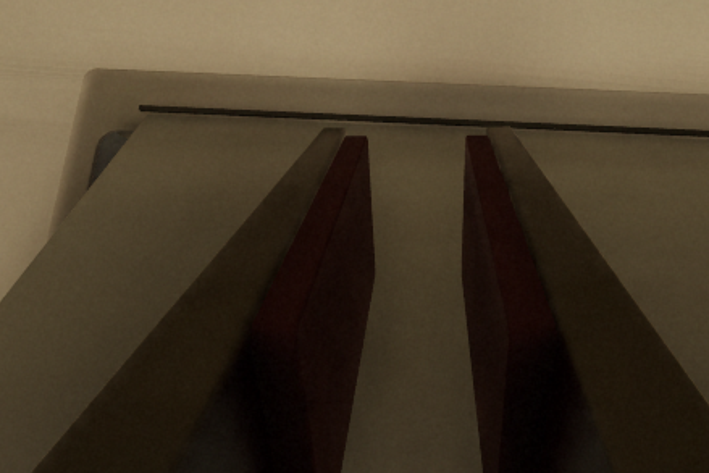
- end effector approach distance point 415,186: 5.4 centimeters
- end effector tip to point 60,212 distance: 12.9 centimeters
